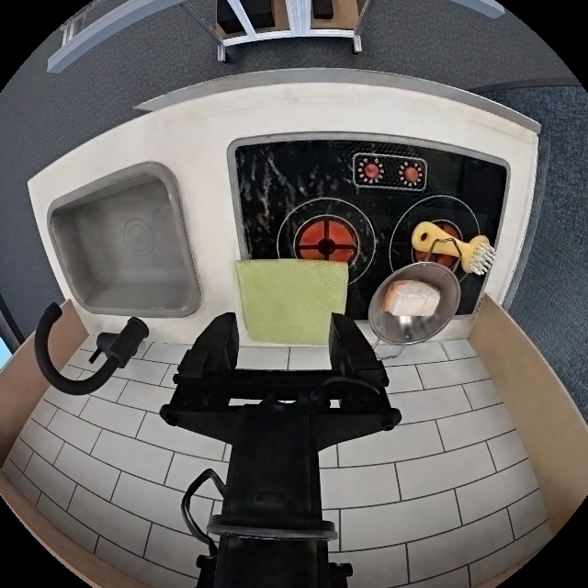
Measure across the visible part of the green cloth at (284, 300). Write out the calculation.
Physical size ≈ 10.9 cm
Edges: (240, 299), (346, 303)
Apparent size = √((346 - 240)² + (303 - 299)²) = 106 px
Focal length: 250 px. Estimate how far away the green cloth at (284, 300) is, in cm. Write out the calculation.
Depth = focal length · physical size / apparent size = 250 · 10.9 / 106 = 25.7 cm
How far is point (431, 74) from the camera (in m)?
0.531
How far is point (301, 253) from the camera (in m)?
0.224
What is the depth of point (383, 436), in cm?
18.5
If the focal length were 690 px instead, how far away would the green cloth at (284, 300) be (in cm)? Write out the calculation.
Depth = focal length · physical size / apparent size = 690 · 10.9 / 106 = 71.0 cm
